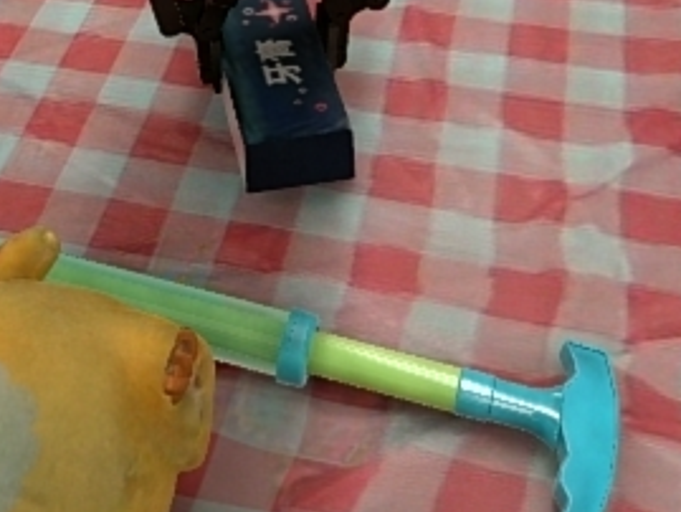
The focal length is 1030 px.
**Question:** distance camera the spot at pixel (669, 477)
(Unit: cm)
**Answer:** 42.5

**Question:** the depth at the green water gun near (593, 434), in cm?
**Answer:** 41.3

**Question:** How far does the camera sit from the dark blue box near (287, 46), in cm?
**Answer:** 51.1

**Question:** For this image, determine the depth of the spot at pixel (439, 247). (Unit: cm)
**Answer:** 49.1

**Question:** I need to know which of the spot at pixel (484, 411) and the spot at pixel (168, 236) is farther from the camera.
**Answer:** spot at pixel (168, 236)

**Question:** What's the distance from my viewpoint to the spot at pixel (662, 16), in cm?
**Answer:** 60.9

**Question:** Depth of the spot at pixel (299, 204) from the viewer, in cm?
**Answer:** 50.3

**Question:** How far back from the lens is the spot at pixel (264, 201), in cm?
**Answer:** 50.3

